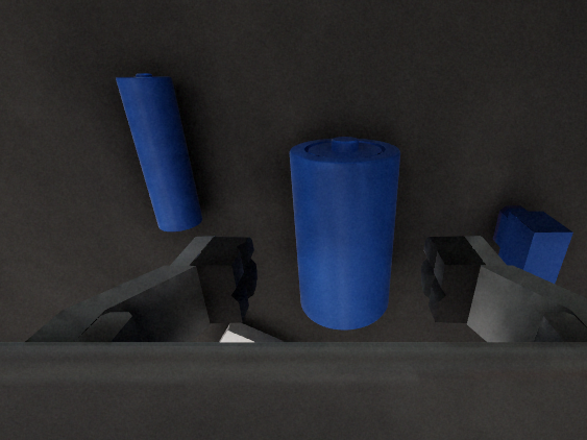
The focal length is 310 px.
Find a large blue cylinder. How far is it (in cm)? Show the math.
Location: (346, 263)
Endpoints: (345, 136), (345, 329)
Size in the image = 329 - 136 = 193 px
Physical size ~ 6.2 cm
Depth = focal length * physical size / size in the image = 310 * 6.2 / 193 = 10.0 cm
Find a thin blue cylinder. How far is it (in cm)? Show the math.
Location: (152, 110)
Endpoints: (142, 74), (186, 229)
Size in the image = sqrt((186 - 142)**2 + (229 - 74)**2) = 161 px
Physical size ~ 5.0 cm
Depth = focal length * physical size / size in the image = 310 * 5.0 / 161 = 9.6 cm
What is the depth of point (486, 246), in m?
0.080
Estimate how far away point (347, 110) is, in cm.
10.8
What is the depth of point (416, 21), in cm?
9.7
